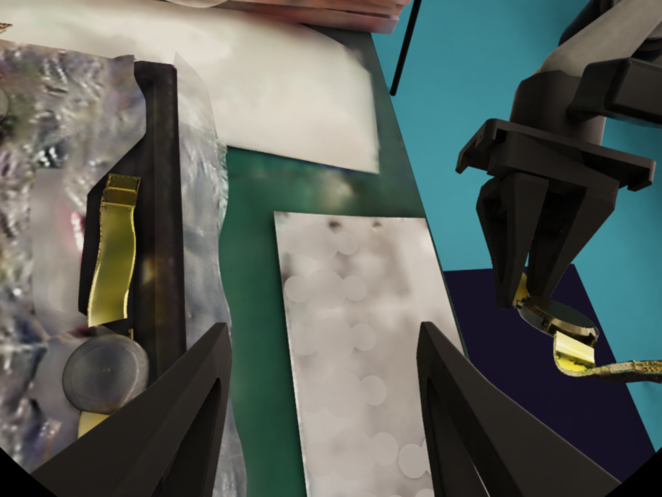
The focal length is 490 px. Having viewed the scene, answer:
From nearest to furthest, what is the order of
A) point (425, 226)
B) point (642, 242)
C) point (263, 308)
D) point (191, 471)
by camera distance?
point (191, 471)
point (263, 308)
point (425, 226)
point (642, 242)

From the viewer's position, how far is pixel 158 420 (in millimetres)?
88

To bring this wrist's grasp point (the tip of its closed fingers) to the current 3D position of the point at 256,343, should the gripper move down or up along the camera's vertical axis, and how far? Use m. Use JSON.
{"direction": "down", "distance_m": 0.051}

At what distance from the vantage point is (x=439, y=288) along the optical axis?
1.528 ft

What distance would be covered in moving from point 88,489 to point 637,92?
0.24 meters

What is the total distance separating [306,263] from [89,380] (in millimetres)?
228

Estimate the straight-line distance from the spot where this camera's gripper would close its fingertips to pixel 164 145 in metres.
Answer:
0.21

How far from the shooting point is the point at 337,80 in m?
0.55

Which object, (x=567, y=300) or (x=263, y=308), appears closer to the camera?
(x=263, y=308)

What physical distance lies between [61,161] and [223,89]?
0.813 feet

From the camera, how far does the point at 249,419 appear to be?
364mm

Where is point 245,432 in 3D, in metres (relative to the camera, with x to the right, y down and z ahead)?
(-0.063, 0.136, 0.360)

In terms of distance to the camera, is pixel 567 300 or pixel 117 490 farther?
pixel 567 300

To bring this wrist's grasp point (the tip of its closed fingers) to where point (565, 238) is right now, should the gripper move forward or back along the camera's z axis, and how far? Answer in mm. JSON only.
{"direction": "forward", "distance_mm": 144}

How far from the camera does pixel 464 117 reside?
176.7 centimetres

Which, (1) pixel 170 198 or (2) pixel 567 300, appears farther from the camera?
(2) pixel 567 300

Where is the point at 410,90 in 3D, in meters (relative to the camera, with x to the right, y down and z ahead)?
(0.283, -0.562, 1.742)

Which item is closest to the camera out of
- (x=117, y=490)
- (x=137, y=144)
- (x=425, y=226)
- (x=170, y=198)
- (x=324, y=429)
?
(x=117, y=490)

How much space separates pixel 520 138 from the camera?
27.9 cm

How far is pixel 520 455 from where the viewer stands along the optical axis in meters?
0.08

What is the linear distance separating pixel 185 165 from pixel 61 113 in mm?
80

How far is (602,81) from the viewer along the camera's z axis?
8.63 inches

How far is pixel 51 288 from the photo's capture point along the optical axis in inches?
9.48

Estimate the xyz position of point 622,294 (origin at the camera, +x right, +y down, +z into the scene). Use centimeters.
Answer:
(95.9, 15.2, 160.1)

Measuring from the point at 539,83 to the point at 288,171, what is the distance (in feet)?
0.82

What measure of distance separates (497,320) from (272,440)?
1.15 m

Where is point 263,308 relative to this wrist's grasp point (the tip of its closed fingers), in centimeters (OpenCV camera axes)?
(-5.5, 2.5, 27.1)
